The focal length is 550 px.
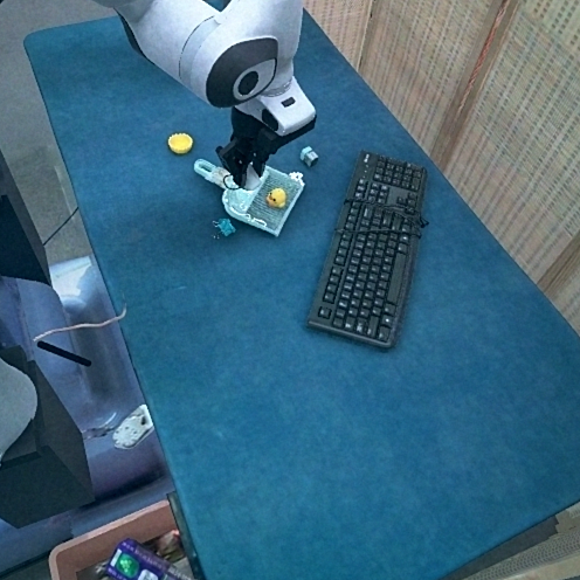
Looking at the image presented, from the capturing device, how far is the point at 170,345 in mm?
869

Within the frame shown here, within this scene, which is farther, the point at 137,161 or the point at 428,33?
the point at 428,33

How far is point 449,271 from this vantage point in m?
1.00

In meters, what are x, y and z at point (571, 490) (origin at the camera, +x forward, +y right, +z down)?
(0.799, 0.408, 0.291)

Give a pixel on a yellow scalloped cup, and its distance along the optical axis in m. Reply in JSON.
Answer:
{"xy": [174, 143], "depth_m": 1.119}

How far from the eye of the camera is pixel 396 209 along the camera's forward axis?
41.55 inches

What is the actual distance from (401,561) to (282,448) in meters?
0.22

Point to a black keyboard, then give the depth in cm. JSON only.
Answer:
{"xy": [361, 236], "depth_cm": 100.4}

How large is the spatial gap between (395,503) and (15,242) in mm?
883

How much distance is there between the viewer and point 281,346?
88.6 centimetres

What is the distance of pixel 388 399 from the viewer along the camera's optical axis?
852mm

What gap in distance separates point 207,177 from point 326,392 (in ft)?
1.52

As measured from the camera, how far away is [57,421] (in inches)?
34.99

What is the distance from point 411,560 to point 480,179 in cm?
108.7

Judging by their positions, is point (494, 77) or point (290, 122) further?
point (494, 77)

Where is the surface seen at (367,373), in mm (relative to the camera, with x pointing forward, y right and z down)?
(873, 124, 133)

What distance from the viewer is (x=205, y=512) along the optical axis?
73.6cm

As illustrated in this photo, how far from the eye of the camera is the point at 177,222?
1010mm

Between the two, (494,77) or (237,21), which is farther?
(494,77)
